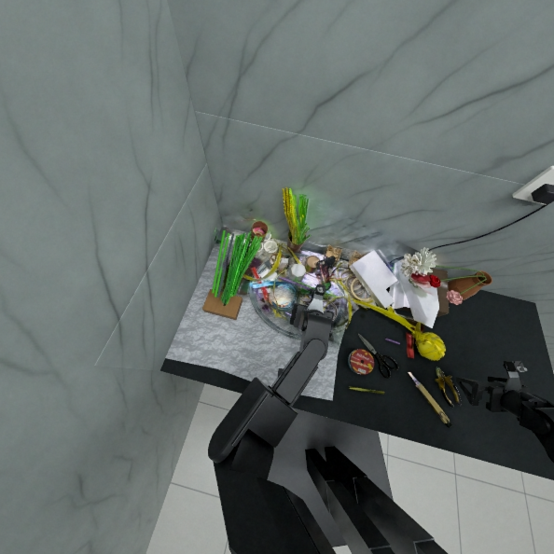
- Need depth of the large white block near (372, 273) from the camera. Answer in inches.
- 31.5 inches.
- Camera-to-tan utility knife near (448, 423) range, in inches?
- 26.3 inches.
- Next, the distance between the tan utility knife near (448, 423) and the white artificial flower near (414, 263). Answer in inches.
- 20.2 inches.
- the depth at the brown rectangular block near (229, 311), in inches?
- 29.4 inches.
- What distance separates the white artificial flower near (414, 263) from the camera, in inches?
- 26.0 inches.
- From pixel (72, 258), how far is the brown rectangular block near (229, 311), in inches?
- 18.5 inches.
- What is the distance between the large white block near (372, 273) and pixel (381, 83), measured point to point, in inches?
- 21.1 inches.
- Could you tell me how far apart pixel (358, 519) and pixel (373, 181) really are, in inches?
- 33.2 inches.
